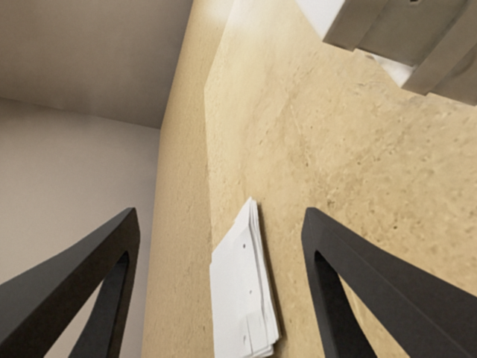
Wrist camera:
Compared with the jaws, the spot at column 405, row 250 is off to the right.
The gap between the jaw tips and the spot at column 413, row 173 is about 36.6 cm.
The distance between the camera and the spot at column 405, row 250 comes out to 37.4 cm.
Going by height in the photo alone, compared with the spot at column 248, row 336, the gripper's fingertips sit higher.
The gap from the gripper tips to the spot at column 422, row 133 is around 37.5 cm.
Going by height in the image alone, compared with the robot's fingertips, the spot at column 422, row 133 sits higher.
